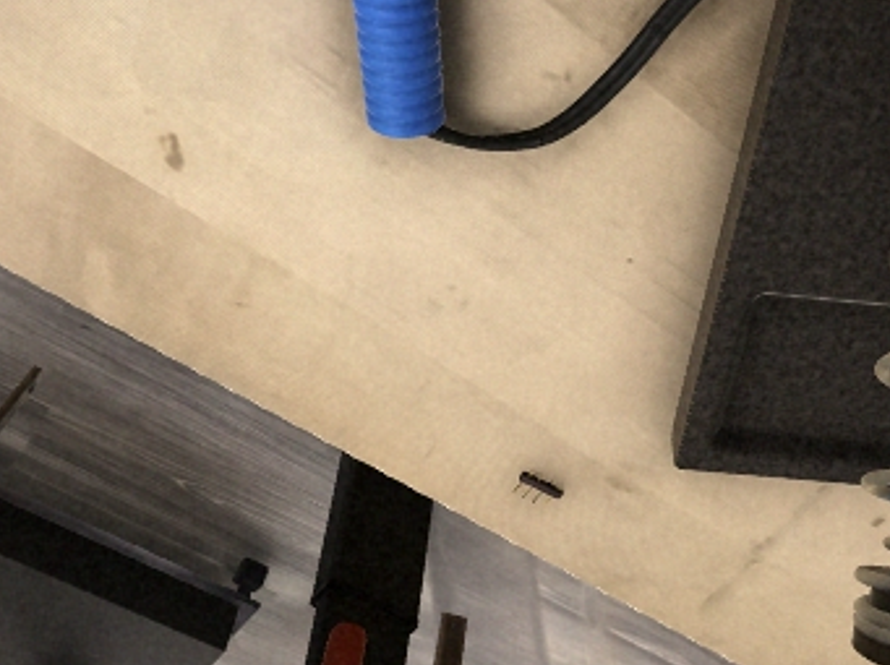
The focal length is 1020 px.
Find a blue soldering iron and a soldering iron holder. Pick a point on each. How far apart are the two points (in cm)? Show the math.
Blue soldering iron: at (387, 53), depth: about 20.0 cm
Soldering iron holder: at (852, 340), depth: about 25.1 cm
Offset in the image plane: about 11.9 cm
Depth offset = 25.1 - 20.0 = 5.1 cm
Total distance = sqrt(offset in the image plane^2 + depth offset^2) = sqrt(11.9^2 + 5.1^2) = 12.9 cm
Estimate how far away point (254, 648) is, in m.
1.881
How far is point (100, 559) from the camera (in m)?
1.560
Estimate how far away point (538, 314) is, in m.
0.261
